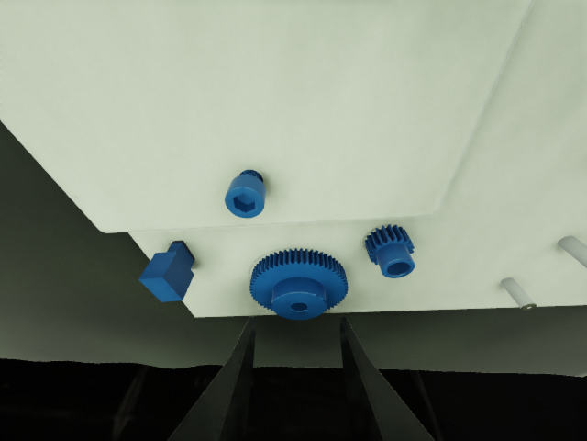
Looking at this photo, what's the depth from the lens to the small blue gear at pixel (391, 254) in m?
0.106 m.

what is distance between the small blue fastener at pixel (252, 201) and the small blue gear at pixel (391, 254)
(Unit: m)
0.071 m.

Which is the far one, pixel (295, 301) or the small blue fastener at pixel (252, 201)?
Pixel (295, 301).

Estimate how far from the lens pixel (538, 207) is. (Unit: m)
0.108 m.

